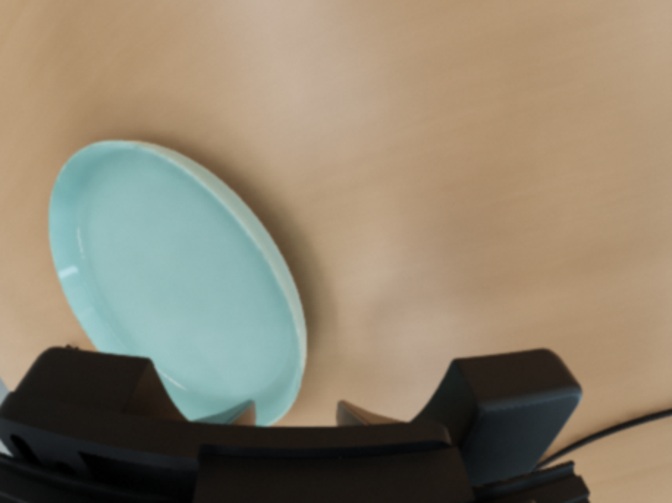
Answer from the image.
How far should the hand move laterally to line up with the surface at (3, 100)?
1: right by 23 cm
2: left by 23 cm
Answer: 2
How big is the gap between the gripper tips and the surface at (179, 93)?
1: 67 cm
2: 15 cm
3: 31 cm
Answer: 2
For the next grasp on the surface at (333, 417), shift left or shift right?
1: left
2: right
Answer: 2
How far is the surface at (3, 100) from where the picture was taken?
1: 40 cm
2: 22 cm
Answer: 2
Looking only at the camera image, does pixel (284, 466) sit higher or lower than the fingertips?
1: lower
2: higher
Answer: 1
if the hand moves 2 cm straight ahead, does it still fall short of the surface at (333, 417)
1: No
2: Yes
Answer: 2
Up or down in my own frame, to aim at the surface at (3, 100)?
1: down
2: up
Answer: 2
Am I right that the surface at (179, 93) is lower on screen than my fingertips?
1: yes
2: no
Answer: 2
